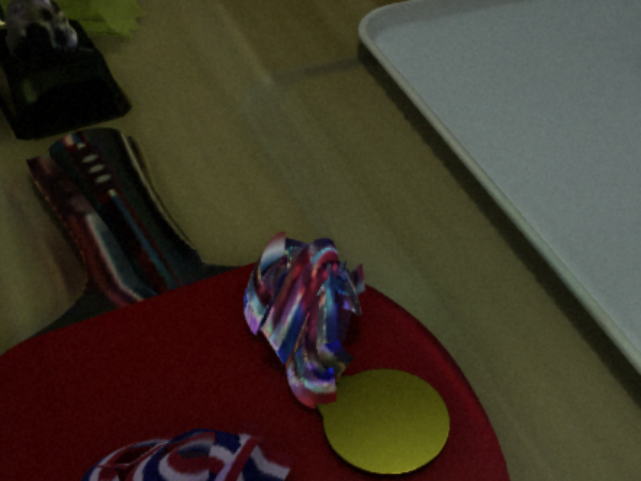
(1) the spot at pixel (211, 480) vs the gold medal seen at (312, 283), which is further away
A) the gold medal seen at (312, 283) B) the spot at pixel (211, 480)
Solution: A
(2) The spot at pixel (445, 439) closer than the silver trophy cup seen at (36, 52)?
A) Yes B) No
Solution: A
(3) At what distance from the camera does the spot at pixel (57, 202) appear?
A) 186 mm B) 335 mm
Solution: B
